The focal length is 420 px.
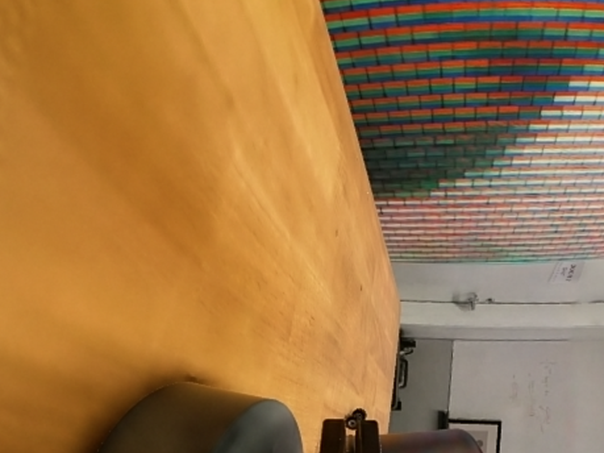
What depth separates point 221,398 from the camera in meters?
0.173

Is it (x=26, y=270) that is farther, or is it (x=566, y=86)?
(x=566, y=86)

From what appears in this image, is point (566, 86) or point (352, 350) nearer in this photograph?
point (352, 350)

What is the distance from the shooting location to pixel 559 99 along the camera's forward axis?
0.672 metres

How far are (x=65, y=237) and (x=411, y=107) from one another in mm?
746

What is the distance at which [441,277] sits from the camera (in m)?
1.983

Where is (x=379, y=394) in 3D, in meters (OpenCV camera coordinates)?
(0.148, 0.337, 0.787)

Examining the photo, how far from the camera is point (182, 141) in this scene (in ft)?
0.641

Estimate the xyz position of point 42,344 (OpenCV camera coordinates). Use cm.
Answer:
(-8.8, 4.0, 12.0)

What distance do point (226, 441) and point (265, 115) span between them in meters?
0.208

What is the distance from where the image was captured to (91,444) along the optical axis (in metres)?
0.136

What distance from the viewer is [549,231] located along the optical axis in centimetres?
107.9

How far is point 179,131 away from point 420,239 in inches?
44.45

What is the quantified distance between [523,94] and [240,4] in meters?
0.648

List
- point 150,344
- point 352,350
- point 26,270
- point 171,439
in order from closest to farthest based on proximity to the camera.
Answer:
point 26,270, point 171,439, point 150,344, point 352,350

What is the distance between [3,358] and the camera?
10.5cm

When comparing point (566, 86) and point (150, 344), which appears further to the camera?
point (566, 86)

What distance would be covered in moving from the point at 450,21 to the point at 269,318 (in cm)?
55.3

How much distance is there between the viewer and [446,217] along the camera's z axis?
1111 mm

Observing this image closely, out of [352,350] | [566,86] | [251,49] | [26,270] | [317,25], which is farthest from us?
[566,86]

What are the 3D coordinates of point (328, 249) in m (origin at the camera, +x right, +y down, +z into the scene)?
(0.027, 0.024, 0.433)

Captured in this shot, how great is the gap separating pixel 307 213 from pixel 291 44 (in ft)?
0.476

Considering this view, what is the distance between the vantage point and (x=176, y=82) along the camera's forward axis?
0.187 m
